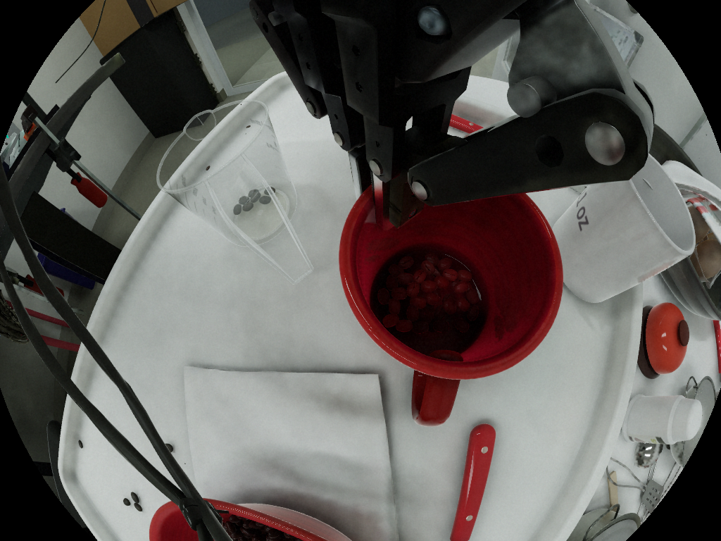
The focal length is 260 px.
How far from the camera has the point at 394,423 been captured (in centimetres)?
13.8

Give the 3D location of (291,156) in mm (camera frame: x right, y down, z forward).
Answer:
(-66, -108, 226)

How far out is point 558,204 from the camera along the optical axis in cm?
18.2

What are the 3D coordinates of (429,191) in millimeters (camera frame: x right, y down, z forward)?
(17, -20, 62)

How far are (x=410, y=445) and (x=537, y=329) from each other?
106 millimetres

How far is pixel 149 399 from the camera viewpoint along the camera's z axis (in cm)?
15.1

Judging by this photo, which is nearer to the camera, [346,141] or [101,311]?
[346,141]

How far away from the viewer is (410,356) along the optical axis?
3.06 inches

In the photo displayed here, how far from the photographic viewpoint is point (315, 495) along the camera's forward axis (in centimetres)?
11.9

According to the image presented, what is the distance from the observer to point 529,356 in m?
0.143

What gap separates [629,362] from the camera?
0.106 metres

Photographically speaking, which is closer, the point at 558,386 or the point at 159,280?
the point at 558,386

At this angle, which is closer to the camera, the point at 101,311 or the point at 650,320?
the point at 650,320

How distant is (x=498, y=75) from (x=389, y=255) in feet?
5.507

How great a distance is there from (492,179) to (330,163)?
0.647ft

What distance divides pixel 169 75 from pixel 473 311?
6.704 feet

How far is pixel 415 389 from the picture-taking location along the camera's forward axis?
0.428 ft
